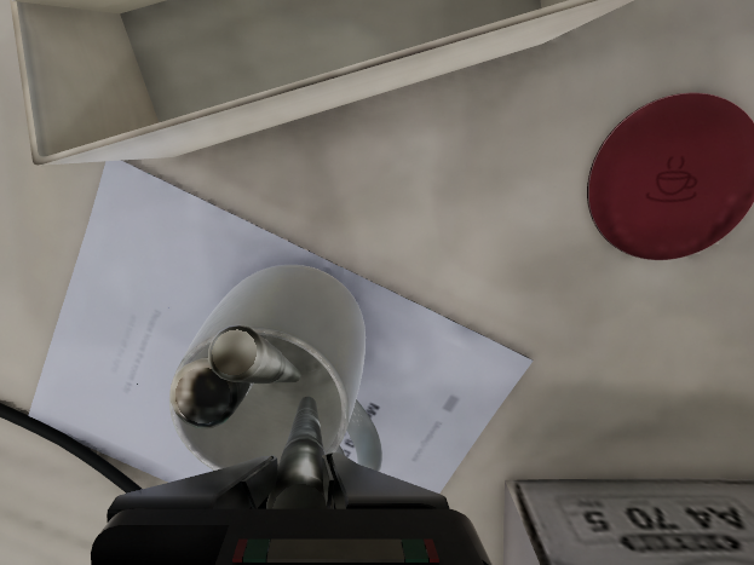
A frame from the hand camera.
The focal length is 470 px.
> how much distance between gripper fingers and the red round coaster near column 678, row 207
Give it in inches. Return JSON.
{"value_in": 10}
